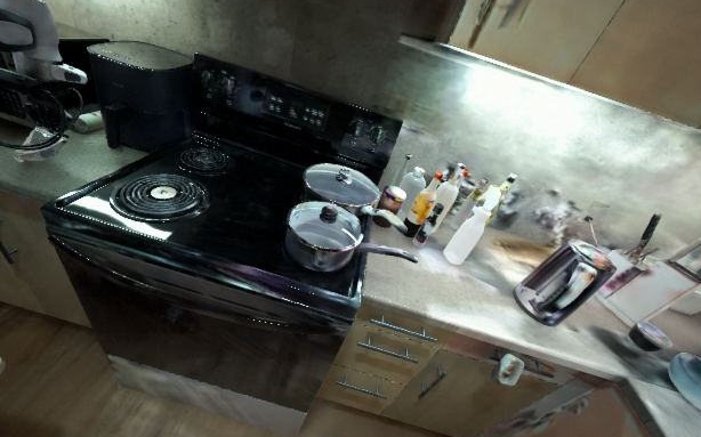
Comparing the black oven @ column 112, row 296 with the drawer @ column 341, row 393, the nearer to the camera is the black oven.
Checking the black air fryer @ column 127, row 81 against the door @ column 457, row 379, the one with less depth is the black air fryer.
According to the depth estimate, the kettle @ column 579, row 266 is 73cm from the camera.
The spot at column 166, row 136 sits 95cm from the camera.
